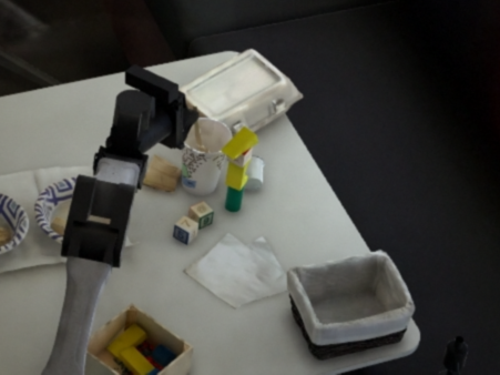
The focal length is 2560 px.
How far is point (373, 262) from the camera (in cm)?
424.3
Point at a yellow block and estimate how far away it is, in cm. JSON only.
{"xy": [235, 180], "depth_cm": 432.7}
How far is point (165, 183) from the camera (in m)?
4.40
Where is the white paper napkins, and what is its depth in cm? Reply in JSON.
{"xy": [255, 280], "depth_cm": 427.2}
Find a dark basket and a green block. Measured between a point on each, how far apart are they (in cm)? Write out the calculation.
Dark basket: at (336, 304), depth: about 425.0 cm
Green block: at (232, 196), depth: about 435.9 cm
Offset in the image plane: about 24.9 cm
Depth offset = 435.9 - 425.0 = 10.9 cm
Distance = sqrt(offset in the image plane^2 + depth offset^2) = sqrt(24.9^2 + 10.9^2) = 27.2 cm
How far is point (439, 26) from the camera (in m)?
5.12
